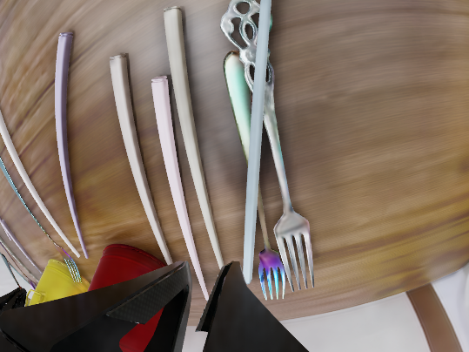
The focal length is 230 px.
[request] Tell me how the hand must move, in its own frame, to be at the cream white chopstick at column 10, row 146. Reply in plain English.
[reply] In the tool frame, the offset from the fingertips to the cream white chopstick at column 10, row 146 is 21cm to the left, 7cm up and 4cm forward.
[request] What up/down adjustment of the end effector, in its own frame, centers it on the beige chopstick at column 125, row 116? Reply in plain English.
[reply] It's 7cm up.
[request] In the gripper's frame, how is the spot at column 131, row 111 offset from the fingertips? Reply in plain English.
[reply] In the gripper's frame, the offset from the fingertips to the spot at column 131, row 111 is 5cm to the left, 8cm up and 4cm forward.
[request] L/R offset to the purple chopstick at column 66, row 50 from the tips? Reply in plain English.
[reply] From here, 9cm to the left.
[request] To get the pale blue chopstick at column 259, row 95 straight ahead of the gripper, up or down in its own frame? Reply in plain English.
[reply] In the gripper frame, the vertical direction toward the pale blue chopstick at column 259, row 95 is up.
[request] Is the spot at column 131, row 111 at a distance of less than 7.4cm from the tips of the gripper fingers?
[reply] no
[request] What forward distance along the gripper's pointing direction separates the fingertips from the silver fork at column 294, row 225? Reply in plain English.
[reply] Approx. 7cm.
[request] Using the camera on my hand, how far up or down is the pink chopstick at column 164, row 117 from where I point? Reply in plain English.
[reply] That's 7cm up, gripper frame.
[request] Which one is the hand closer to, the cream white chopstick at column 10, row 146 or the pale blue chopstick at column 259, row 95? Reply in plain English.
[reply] It's the pale blue chopstick.
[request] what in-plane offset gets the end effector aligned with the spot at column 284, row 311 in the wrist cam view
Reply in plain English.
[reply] Move 5cm to the right and 16cm down to align with the spot at column 284, row 311.
